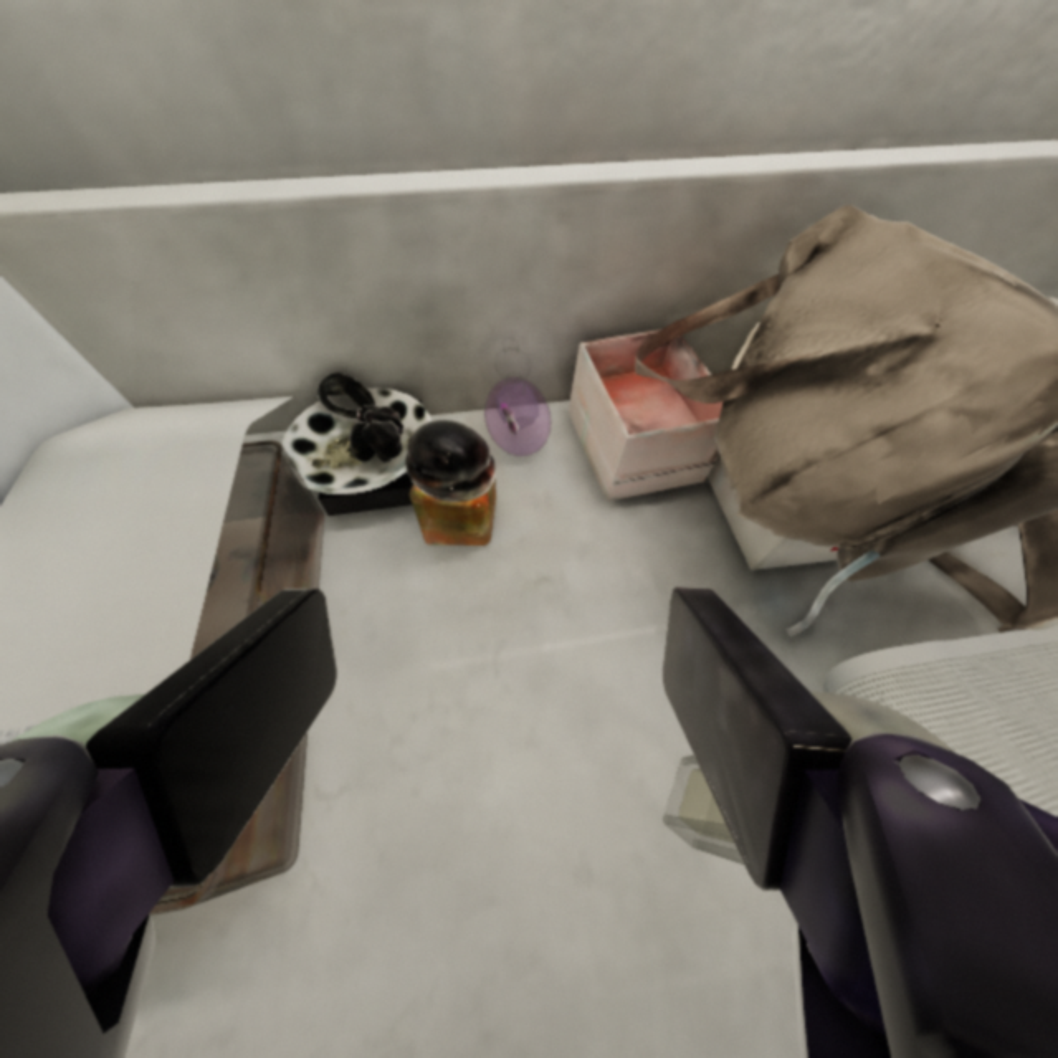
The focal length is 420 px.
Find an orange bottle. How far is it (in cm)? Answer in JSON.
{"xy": [433, 516], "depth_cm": 25.3}
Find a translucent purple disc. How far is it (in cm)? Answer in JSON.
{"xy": [518, 404], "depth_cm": 29.7}
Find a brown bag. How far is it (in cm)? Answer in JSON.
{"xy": [926, 420], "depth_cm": 15.3}
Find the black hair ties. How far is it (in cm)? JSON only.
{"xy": [379, 433], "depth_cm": 26.1}
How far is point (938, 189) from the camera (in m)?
0.263
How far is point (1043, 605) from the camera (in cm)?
24.1
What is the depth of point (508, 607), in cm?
25.8
